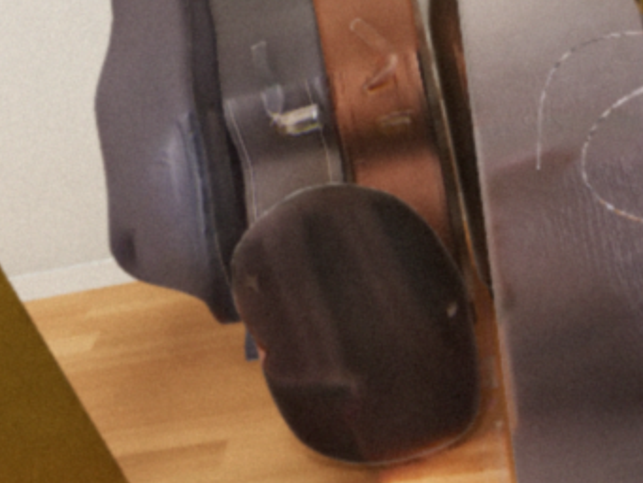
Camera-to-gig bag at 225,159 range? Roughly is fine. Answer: 4 ft
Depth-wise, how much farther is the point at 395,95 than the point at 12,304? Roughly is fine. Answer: 2 ft
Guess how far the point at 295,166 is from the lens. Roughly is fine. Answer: 4 ft
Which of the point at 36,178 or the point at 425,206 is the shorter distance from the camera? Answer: the point at 425,206
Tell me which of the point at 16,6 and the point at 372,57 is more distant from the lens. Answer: the point at 16,6
